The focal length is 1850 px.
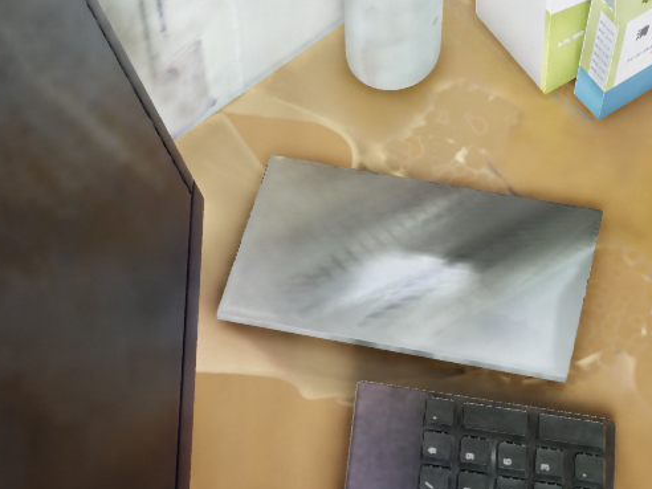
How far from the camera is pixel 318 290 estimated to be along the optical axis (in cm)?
98.4

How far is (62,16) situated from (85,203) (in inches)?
2.89

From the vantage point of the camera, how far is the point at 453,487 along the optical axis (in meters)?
0.91

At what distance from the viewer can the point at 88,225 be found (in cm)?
72.5

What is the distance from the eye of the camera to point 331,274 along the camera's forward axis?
3.245 feet

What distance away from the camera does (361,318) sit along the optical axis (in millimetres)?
973

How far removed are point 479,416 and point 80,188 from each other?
288 mm

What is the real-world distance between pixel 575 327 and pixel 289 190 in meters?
0.18

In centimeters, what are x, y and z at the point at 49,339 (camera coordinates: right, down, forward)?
(-10.0, 3.4, 66.9)

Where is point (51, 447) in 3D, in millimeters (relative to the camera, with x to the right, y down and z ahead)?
(-98, 72, 658)

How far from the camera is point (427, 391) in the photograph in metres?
0.94

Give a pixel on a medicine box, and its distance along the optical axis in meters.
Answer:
(636,39), 0.999 meters

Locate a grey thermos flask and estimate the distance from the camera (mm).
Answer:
(399, 27), 1007 mm

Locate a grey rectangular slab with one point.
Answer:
[451, 252]

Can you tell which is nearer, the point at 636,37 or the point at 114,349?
the point at 114,349

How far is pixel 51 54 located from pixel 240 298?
0.992ft

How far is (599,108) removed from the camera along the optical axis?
103.8 cm

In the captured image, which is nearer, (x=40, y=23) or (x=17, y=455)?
(x=17, y=455)

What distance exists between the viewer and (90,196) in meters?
0.73

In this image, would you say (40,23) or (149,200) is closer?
(40,23)
